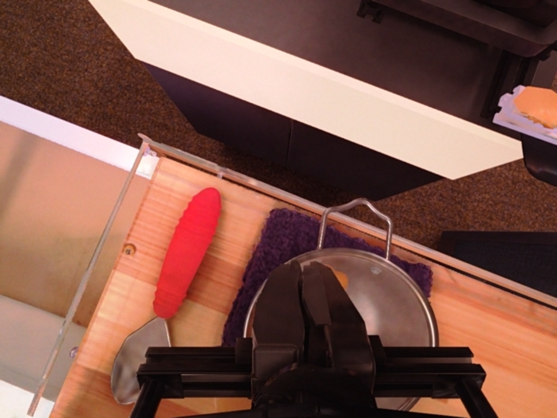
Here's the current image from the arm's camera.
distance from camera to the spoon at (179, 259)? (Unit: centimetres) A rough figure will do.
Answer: 19 centimetres
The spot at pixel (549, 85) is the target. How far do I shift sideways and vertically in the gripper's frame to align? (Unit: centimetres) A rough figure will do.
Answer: right 20 centimetres, up 7 centimetres
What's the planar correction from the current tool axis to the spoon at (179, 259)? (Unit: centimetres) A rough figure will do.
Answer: left 7 centimetres, down 2 centimetres
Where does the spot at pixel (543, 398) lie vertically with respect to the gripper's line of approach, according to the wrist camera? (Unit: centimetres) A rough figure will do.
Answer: down 10 centimetres
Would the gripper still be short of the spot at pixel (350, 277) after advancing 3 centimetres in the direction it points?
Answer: yes
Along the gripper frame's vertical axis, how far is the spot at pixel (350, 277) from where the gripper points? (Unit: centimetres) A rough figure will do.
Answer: down 3 centimetres
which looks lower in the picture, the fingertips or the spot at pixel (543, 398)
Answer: the spot at pixel (543, 398)
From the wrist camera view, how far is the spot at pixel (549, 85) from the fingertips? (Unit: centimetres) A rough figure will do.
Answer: 27 centimetres
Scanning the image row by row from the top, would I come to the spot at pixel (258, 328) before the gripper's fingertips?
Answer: no
